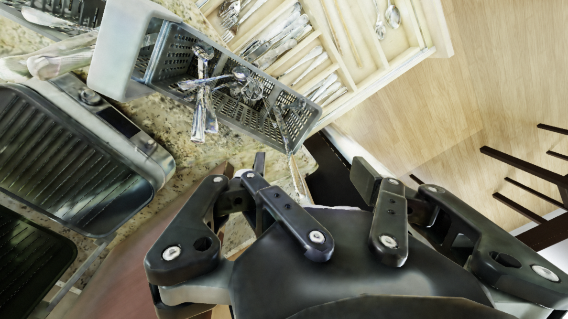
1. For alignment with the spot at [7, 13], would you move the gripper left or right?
left
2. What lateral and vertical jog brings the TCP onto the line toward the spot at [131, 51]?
left 159 mm, then up 90 mm
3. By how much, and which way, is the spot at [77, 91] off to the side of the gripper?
left 380 mm
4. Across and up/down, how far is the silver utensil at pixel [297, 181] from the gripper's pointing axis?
right 4 mm, then down 79 mm
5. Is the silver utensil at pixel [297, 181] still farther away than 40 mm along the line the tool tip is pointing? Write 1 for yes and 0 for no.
1
